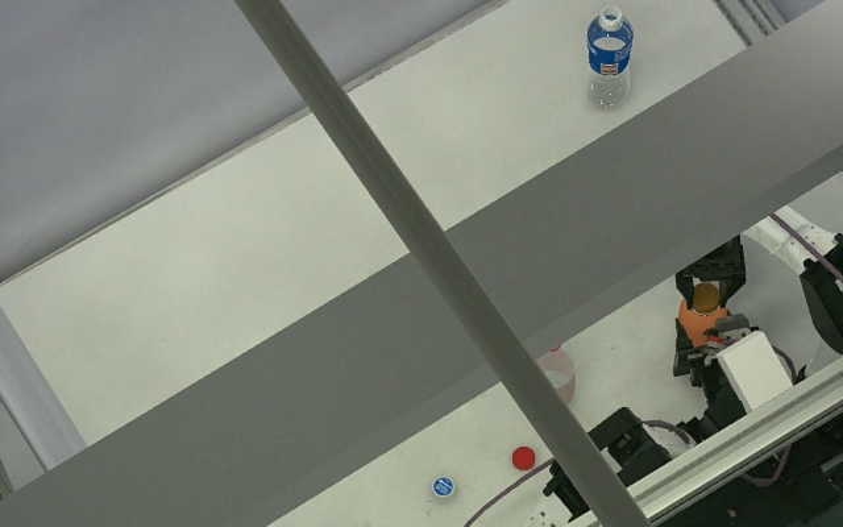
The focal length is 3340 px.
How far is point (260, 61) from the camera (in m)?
4.529
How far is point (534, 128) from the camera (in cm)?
465.3
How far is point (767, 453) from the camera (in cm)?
340.4
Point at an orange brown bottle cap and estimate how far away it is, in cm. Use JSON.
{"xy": [707, 291], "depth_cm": 440.6}
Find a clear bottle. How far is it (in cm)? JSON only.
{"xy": [619, 32], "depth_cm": 450.2}
